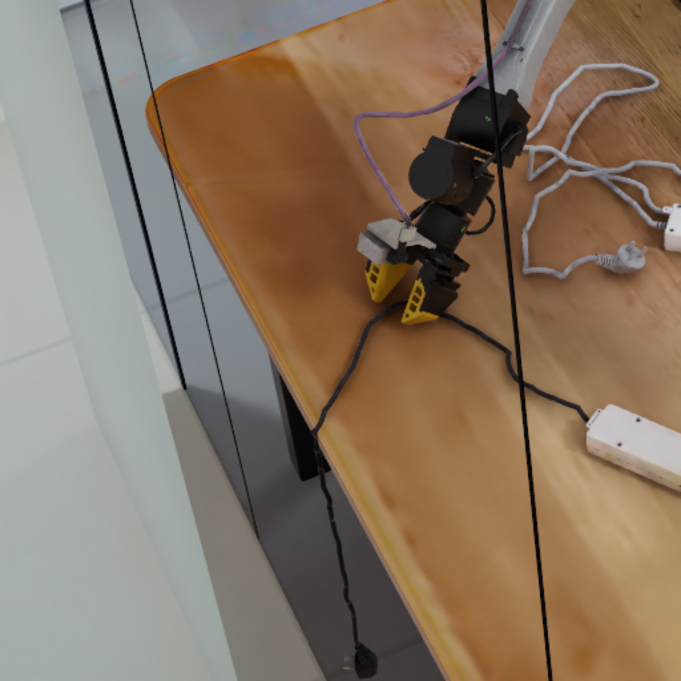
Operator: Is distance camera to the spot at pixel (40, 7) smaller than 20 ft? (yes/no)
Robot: yes
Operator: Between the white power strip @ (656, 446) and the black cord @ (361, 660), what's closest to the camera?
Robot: white power strip
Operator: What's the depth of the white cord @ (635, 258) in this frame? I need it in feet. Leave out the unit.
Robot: 9.7
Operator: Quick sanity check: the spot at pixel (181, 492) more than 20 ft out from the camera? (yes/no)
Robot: no
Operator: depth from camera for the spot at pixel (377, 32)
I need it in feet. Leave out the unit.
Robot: 10.8
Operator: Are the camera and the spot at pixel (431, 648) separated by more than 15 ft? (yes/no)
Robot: no
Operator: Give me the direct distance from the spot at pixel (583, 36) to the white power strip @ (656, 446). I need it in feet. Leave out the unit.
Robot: 2.4
